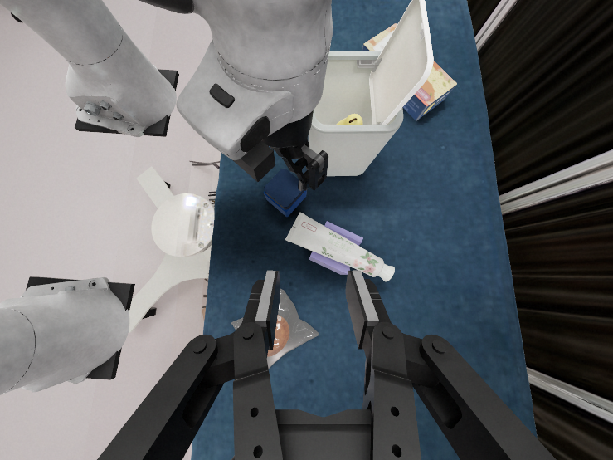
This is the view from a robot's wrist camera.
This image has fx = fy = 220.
> The surface at column 415, row 75 or the white tube located at column 342, row 248, farther from camera?
The more distant is the white tube located at column 342, row 248.
> The surface at column 411, row 41 or the surface at column 427, row 136, farther from camera?
The more distant is the surface at column 427, row 136.
> The surface at column 288, row 389 or the surface at column 293, row 454, farther from camera?
The more distant is the surface at column 288, row 389.
